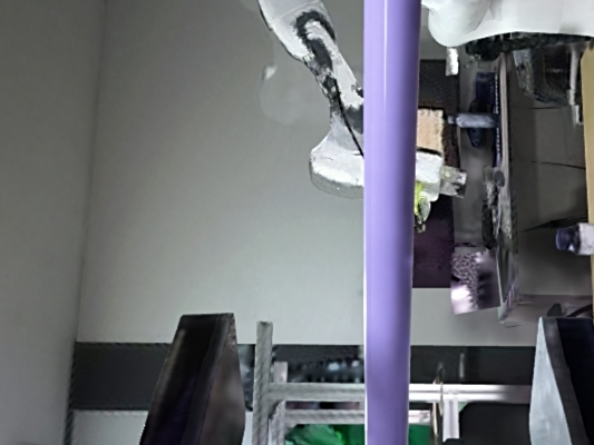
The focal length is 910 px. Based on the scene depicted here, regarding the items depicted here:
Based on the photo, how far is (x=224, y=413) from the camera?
0.120 m

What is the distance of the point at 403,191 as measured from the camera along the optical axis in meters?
0.119

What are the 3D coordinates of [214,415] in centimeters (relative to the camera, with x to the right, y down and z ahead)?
(-1.0, 2.4, 11.5)

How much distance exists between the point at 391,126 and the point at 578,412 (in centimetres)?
4.2

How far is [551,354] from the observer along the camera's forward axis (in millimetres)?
116

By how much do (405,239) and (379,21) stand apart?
3.0 centimetres

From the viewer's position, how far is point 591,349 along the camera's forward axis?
0.382 ft

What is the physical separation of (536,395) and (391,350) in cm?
2.2

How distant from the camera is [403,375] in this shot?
13.4 centimetres

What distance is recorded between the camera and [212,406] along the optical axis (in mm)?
114

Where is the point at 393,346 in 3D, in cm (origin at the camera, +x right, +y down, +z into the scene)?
(1.4, 1.8, 13.1)

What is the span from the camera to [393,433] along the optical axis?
0.139 metres

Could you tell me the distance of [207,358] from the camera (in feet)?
0.387

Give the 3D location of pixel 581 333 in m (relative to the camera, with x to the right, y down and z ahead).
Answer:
(0.038, 0.015, 0.119)

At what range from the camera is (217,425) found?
0.116 m

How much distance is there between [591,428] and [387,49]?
2.02 inches
